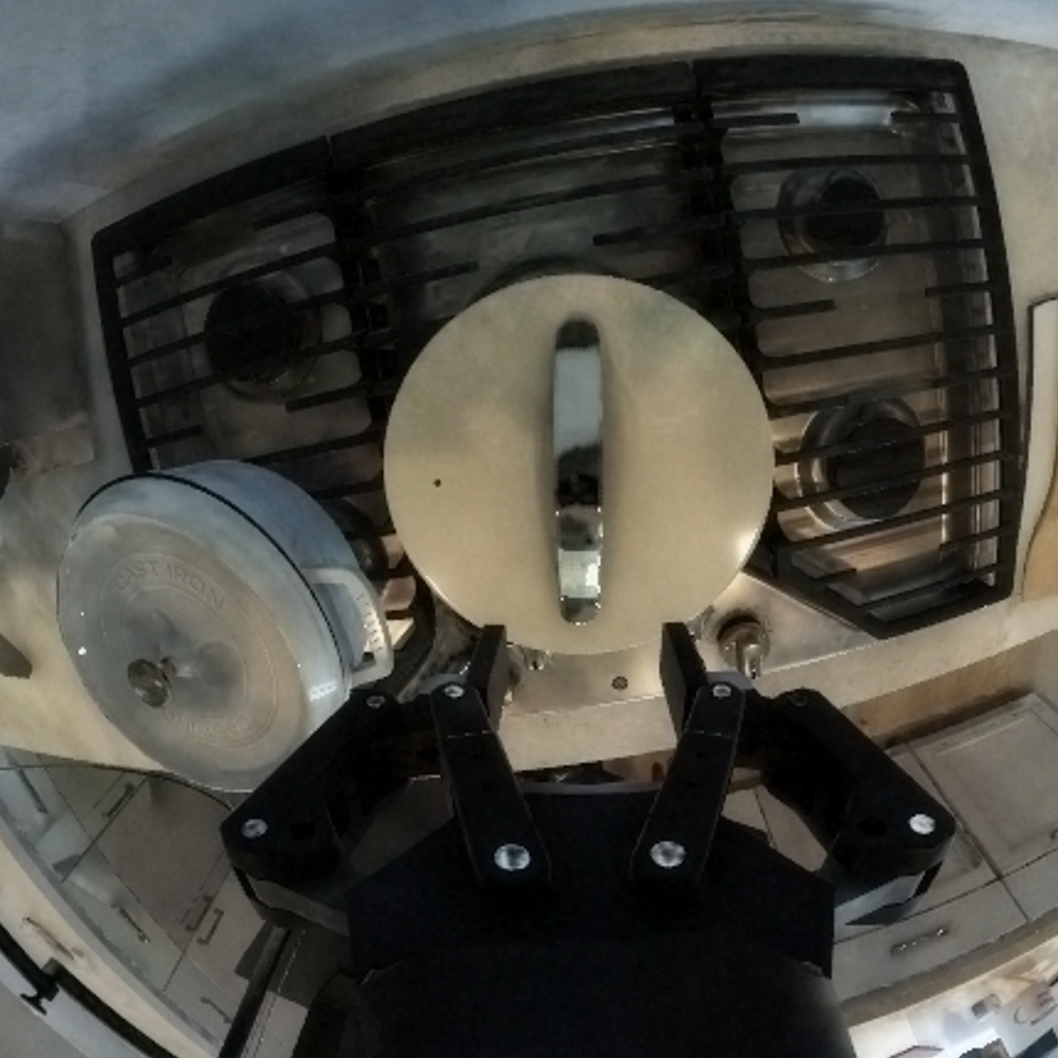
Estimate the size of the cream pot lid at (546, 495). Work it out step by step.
Physical size ≈ 20.0 cm
Endpoints: (443, 599), (715, 327)
Apparent size = √((715 − 443)² + (599 − 327)²) = 385 px
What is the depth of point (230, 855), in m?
0.079
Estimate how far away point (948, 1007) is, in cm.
72.2
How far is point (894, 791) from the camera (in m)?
0.094
